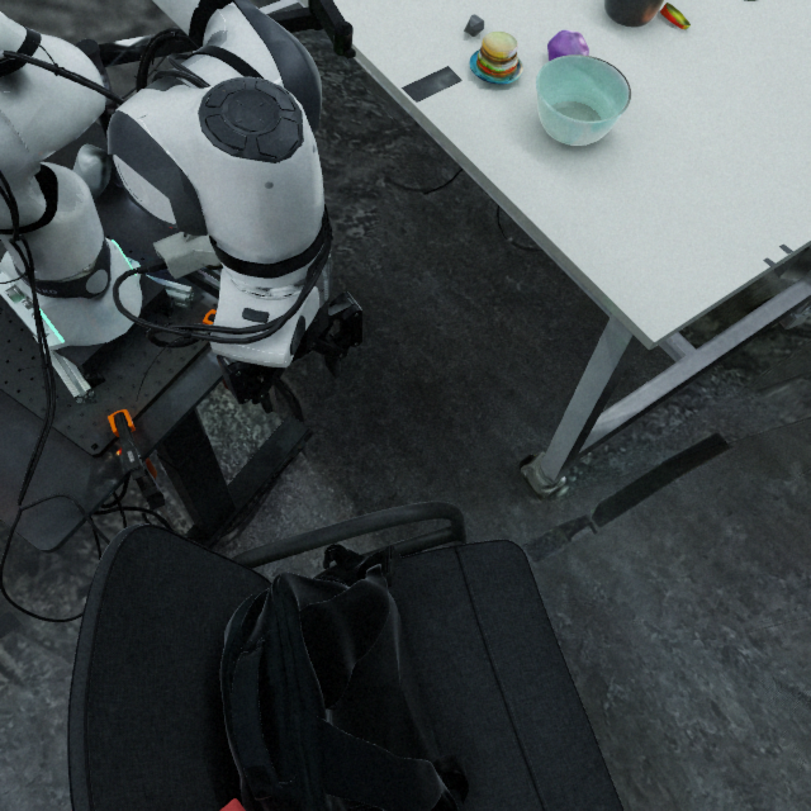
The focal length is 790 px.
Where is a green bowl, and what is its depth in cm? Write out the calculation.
Position in the image: (593, 94)
Edges: (537, 100), (630, 100)
Apparent span = 630 - 537 = 93 px
Real span ≈ 15.5 cm
Depth = focal length · real span / apparent span = 790 · 15.5 / 93 = 131.7 cm
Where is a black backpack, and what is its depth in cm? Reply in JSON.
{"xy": [341, 678], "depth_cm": 92.9}
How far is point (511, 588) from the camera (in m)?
1.34
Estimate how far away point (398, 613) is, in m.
1.27
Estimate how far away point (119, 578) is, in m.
0.84
